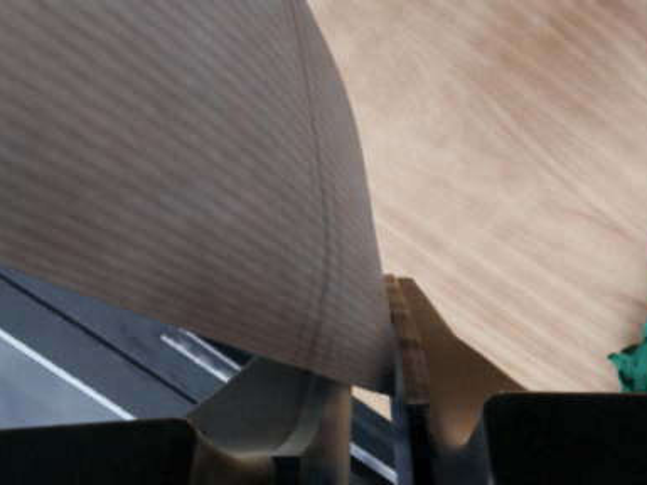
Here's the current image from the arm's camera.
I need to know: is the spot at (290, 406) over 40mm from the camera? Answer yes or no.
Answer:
Yes.
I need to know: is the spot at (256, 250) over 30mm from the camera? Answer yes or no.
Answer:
Yes.
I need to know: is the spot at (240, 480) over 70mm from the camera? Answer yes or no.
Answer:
No.
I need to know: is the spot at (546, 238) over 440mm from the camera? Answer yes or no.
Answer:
No.
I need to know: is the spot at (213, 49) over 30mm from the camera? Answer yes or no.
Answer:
Yes.
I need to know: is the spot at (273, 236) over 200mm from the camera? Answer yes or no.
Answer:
No.
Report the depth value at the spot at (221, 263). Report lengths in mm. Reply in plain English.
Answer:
68mm from the camera.
